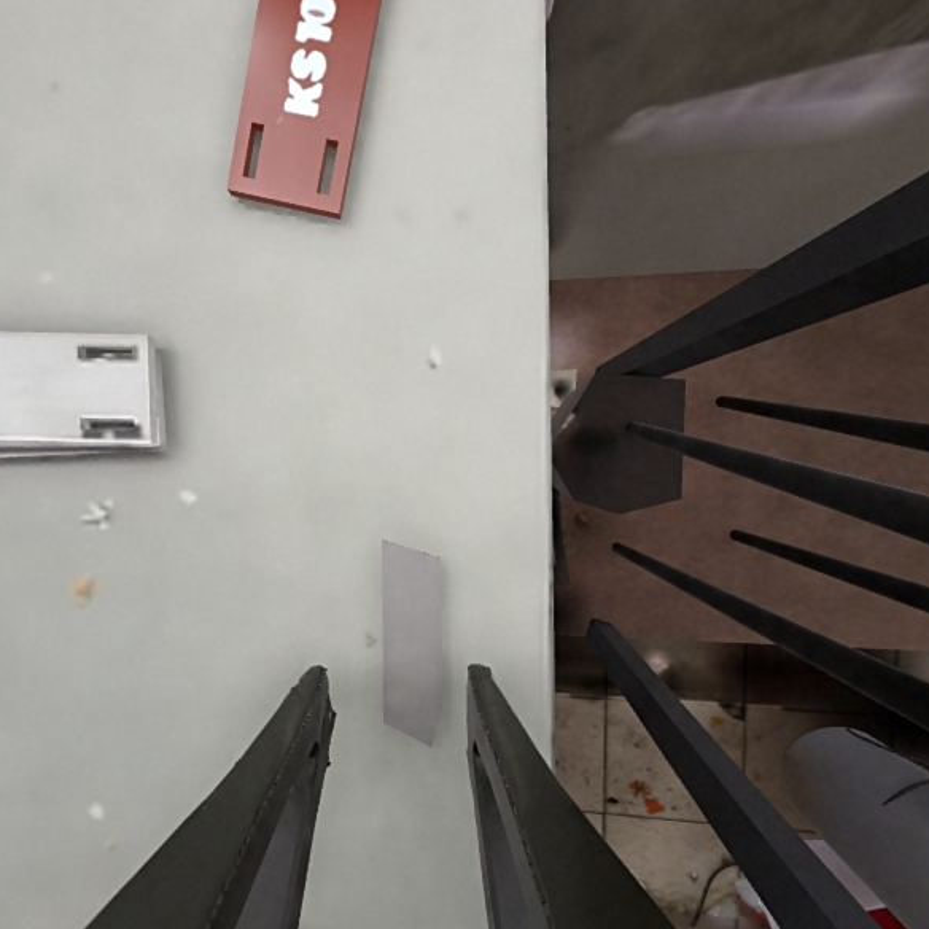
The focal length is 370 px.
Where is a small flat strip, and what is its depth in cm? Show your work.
Location: (409, 618)
Edge pixels: (411, 549), (413, 738)
Span in the image = √((413 − 411)² + (738 − 549)²) = 189 px
Real span ≈ 5.2 cm
Depth = focal length × real span / span in the image = 370 × 5.2 / 189 = 10.2 cm
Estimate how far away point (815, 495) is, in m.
0.23
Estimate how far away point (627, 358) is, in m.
0.59
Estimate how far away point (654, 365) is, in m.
0.51
